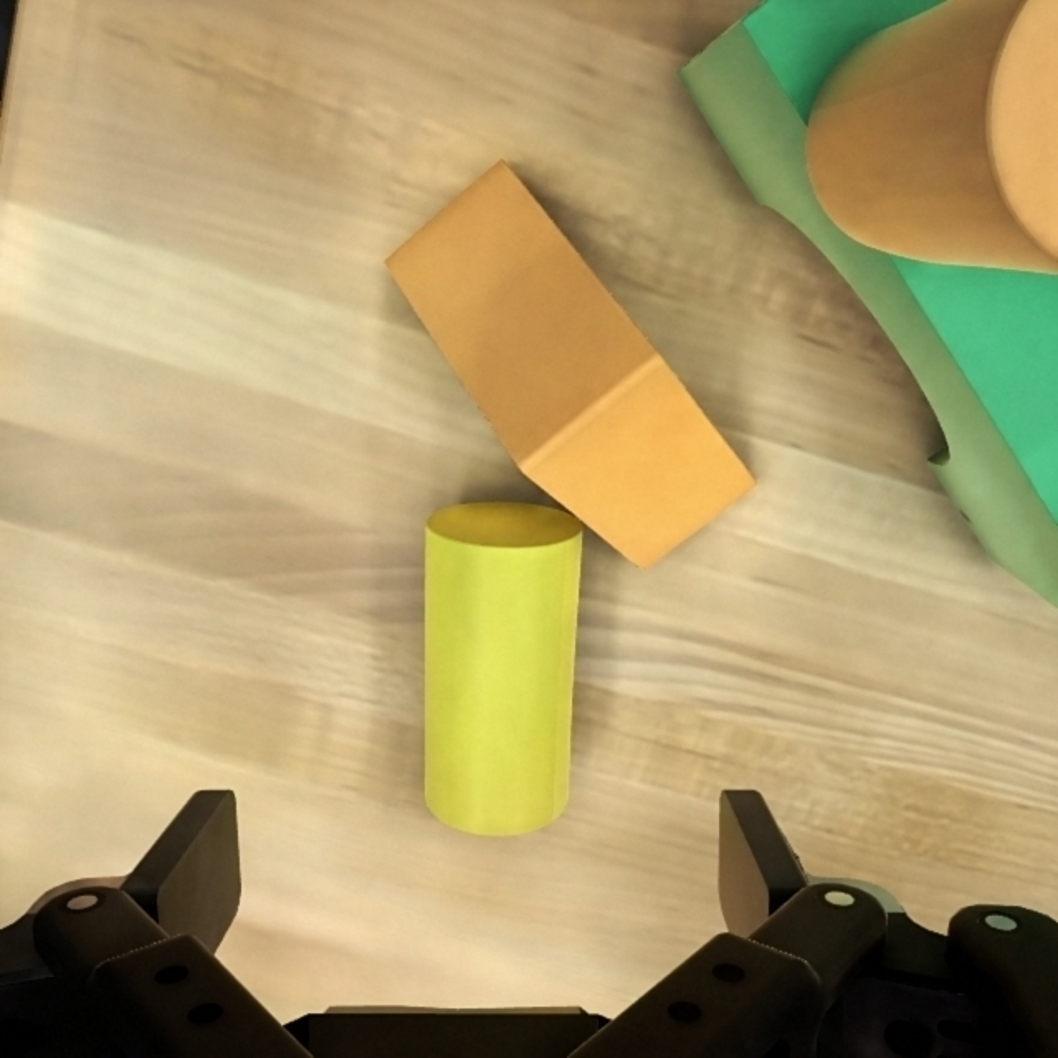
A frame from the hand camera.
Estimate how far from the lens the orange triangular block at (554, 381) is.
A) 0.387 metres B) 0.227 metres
B
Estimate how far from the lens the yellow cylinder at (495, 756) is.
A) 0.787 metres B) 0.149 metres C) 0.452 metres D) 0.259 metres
D
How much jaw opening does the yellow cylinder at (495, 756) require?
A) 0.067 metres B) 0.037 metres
B
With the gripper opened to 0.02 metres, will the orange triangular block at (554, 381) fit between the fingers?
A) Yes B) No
B
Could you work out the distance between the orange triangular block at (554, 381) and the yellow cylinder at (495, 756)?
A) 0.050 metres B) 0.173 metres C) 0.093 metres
C
